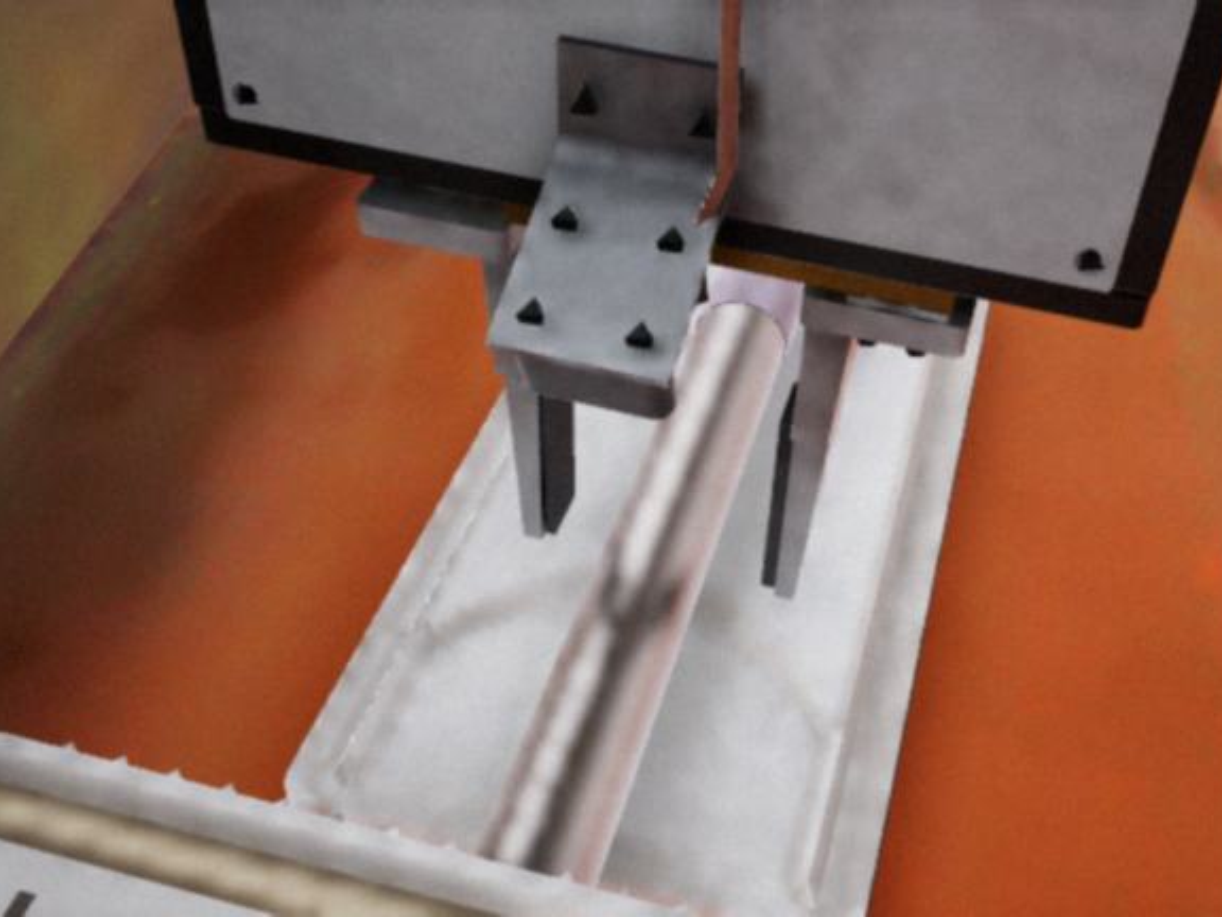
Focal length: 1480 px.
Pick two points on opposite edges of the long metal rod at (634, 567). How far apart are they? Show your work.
Real size ~ 2.2 cm
Edge pixels: (600, 555), (699, 591)
Size in the image = sqrt((699 - 600)**2 + (591 - 555)**2) = 105 px
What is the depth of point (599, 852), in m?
0.257
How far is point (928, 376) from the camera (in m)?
0.379
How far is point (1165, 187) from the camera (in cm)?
20.2
